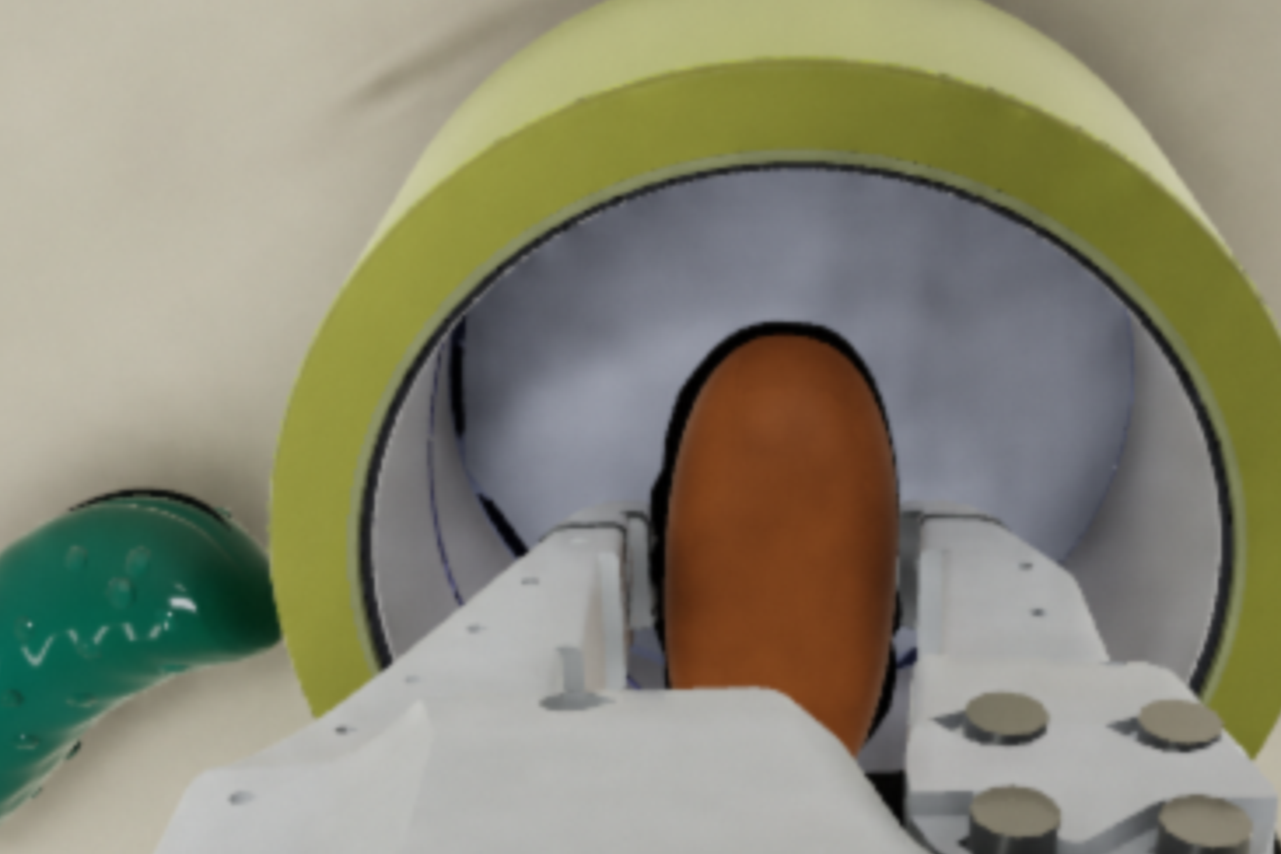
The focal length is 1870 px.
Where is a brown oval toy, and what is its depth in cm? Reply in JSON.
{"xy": [796, 460], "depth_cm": 16.4}
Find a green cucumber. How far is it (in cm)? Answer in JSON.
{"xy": [8, 687], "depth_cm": 20.4}
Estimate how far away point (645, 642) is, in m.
0.23
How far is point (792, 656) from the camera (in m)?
0.17
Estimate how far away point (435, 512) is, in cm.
20.2
